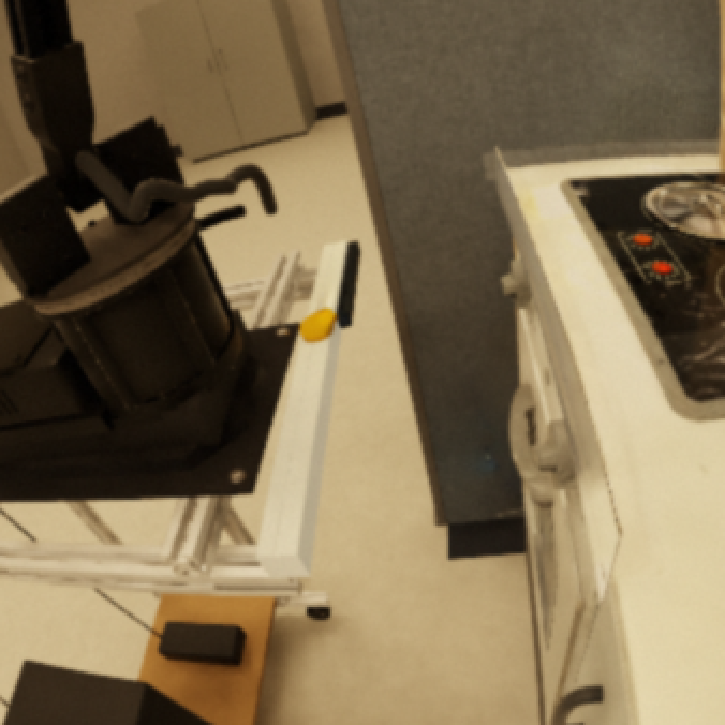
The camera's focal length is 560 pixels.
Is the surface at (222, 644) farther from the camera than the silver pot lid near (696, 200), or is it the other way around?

I think the surface at (222, 644).

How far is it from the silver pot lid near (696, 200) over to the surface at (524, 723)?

Close to 72.4 cm.

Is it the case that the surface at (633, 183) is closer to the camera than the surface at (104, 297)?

No.

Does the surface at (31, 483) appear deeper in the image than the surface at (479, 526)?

No.

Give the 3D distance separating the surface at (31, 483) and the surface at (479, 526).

Close to 81.3 cm.

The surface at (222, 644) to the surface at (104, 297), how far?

Around 71.1 cm.

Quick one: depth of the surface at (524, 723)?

The camera is 66.6 cm from the surface at (524, 723).

